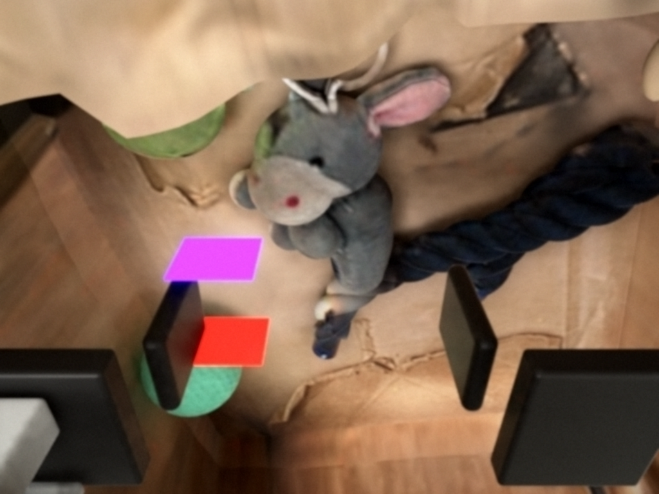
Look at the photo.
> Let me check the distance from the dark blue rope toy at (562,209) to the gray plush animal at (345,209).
7.5 cm
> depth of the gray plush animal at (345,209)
15.7 cm
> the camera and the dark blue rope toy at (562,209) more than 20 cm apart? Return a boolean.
False
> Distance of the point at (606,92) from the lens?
15.4 cm
